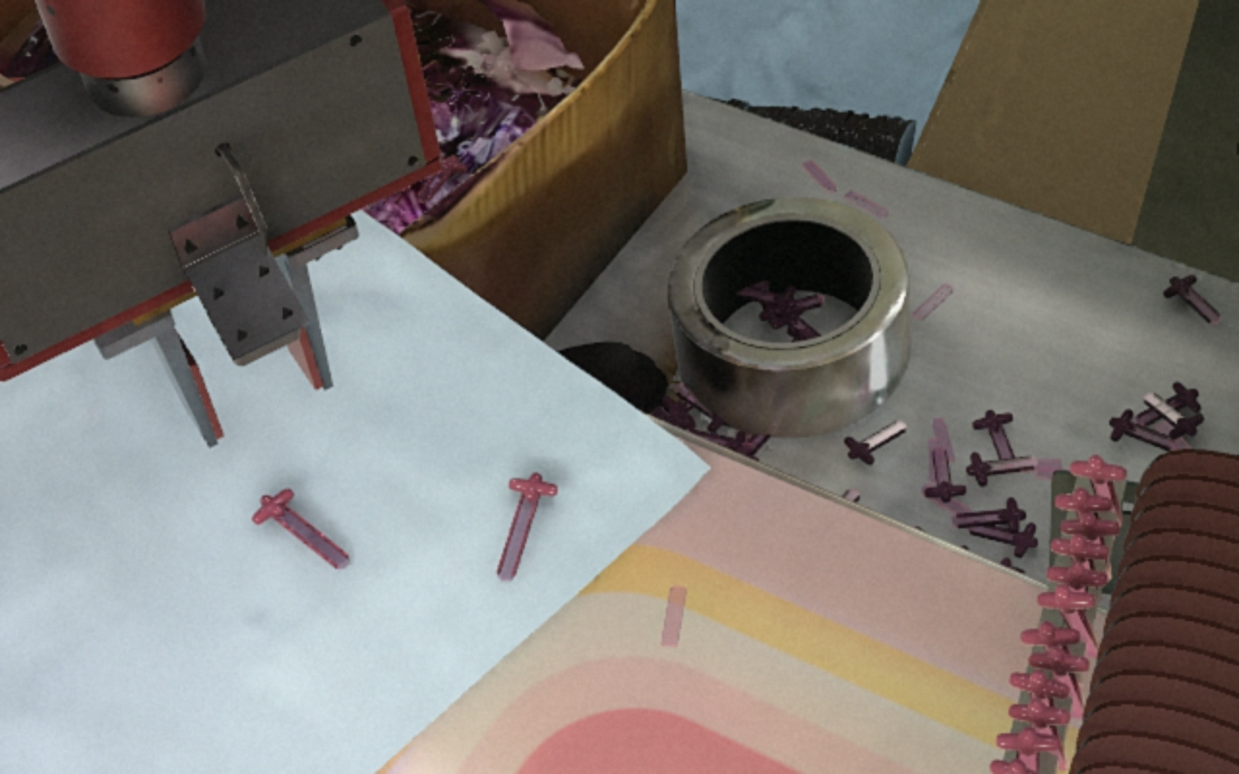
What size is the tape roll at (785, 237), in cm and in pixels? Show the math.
True span ≈ 10.4 cm
Edges: (671, 322), (909, 313)
Span in pixels = √((909 - 671)² + (322 - 313)²) = 238 px
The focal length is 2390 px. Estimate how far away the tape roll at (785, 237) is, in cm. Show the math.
Depth = focal length · true span / span in pixels = 2390 · 10.4 / 238 = 104.4 cm
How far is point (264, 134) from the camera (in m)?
0.743
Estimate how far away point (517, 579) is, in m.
0.835
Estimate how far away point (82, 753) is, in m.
0.805
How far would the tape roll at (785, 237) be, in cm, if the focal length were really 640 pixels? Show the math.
Depth = focal length · true span / span in pixels = 640 · 10.4 / 238 = 28.0 cm
